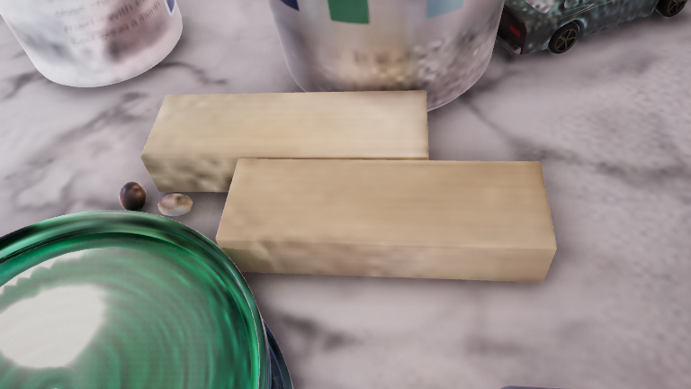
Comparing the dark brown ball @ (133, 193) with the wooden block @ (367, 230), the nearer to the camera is the wooden block.
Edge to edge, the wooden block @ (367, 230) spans 2.8 cm.
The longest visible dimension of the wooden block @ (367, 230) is 7.5 cm.
